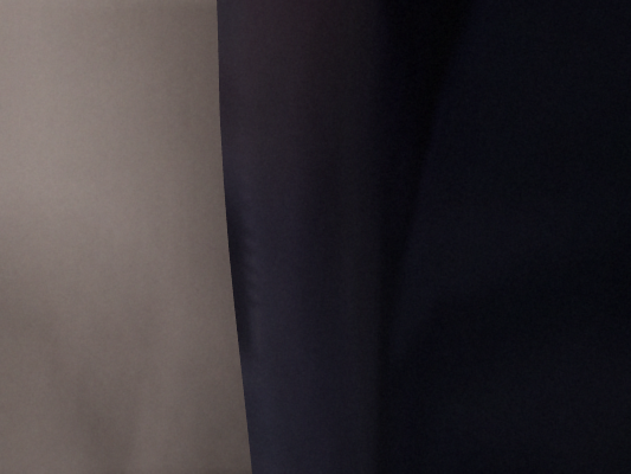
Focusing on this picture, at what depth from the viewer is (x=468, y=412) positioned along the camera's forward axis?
17.2 centimetres

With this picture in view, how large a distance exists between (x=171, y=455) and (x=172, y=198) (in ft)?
0.172

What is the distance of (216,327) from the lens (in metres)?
0.161

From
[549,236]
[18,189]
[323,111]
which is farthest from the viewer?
[549,236]

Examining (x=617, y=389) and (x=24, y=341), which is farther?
(x=617, y=389)

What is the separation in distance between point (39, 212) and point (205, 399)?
0.162 ft

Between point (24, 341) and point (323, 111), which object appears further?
point (24, 341)

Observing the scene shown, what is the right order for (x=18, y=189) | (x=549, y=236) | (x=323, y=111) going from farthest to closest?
(x=549, y=236) > (x=18, y=189) > (x=323, y=111)

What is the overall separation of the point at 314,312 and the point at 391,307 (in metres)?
0.040

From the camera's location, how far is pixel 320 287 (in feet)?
0.392

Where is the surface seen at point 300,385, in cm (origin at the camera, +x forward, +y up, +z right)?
(11.5, -2.1, -0.2)

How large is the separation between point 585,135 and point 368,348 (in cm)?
6.7

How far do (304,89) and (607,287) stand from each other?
0.316ft

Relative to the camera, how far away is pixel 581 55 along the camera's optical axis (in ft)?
0.540

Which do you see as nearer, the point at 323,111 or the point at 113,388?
the point at 323,111

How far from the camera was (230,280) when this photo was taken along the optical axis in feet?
0.524

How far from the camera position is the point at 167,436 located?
16.2cm

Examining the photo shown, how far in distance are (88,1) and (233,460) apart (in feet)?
0.309

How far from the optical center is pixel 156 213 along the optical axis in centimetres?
15.4

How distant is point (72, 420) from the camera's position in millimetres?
156

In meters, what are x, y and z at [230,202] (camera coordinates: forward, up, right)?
(0.108, 0.005, -0.011)

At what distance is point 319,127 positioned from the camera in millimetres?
116

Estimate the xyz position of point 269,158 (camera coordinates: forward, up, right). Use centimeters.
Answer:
(10.7, 1.0, -0.6)
